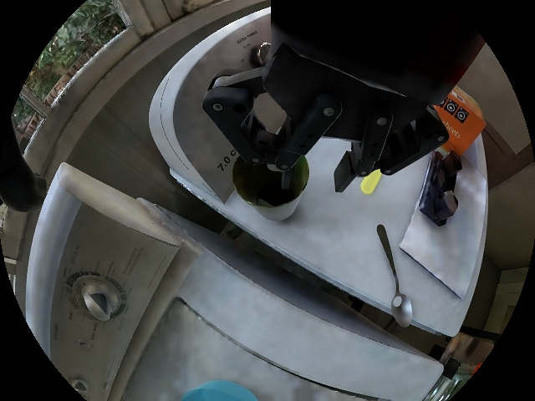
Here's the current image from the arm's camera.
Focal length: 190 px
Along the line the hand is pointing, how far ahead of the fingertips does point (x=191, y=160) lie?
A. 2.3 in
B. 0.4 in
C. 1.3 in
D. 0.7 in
C.

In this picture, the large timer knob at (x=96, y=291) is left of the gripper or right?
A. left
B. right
A.

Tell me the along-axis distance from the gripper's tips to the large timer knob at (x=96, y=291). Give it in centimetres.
1.5 cm

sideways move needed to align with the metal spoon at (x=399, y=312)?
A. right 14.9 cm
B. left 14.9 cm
A.

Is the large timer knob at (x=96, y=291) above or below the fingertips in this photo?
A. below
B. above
A.

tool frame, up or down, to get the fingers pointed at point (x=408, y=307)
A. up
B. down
B.

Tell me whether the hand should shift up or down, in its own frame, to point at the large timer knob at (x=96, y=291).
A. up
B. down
B.

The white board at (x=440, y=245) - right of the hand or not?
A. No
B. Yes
B.

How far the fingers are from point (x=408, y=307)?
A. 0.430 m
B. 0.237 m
B.

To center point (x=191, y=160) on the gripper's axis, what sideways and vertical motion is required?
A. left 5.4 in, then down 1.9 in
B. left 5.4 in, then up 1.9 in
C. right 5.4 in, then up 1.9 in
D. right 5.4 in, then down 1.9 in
B.

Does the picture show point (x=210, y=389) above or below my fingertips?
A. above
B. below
B.

